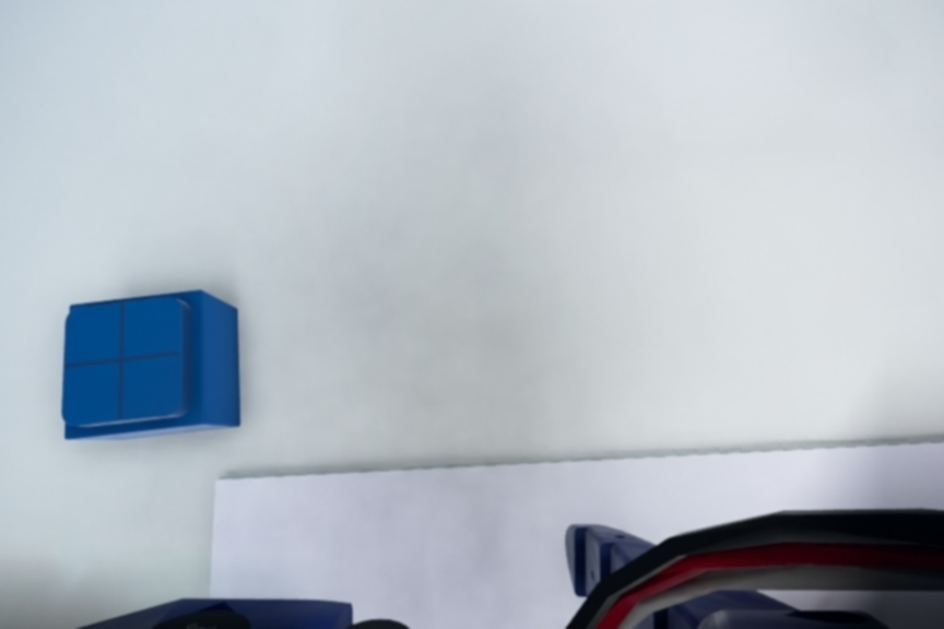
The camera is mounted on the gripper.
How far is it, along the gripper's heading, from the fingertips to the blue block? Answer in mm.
17 mm
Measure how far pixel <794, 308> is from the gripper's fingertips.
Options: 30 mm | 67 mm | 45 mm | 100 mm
100 mm
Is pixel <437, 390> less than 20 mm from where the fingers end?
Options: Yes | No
No
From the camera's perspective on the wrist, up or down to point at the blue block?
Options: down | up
up
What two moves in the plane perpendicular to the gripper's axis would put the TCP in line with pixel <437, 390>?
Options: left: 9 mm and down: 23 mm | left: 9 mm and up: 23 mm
left: 9 mm and up: 23 mm
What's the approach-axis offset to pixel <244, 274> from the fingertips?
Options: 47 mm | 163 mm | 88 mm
47 mm
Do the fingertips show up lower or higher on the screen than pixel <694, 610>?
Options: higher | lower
higher
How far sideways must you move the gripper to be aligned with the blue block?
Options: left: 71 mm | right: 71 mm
left: 71 mm
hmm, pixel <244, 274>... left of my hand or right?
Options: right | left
left
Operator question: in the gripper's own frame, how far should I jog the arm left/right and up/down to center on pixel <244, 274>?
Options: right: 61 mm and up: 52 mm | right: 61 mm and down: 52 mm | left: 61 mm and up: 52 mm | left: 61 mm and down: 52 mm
left: 61 mm and up: 52 mm
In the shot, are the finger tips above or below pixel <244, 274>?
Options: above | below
below
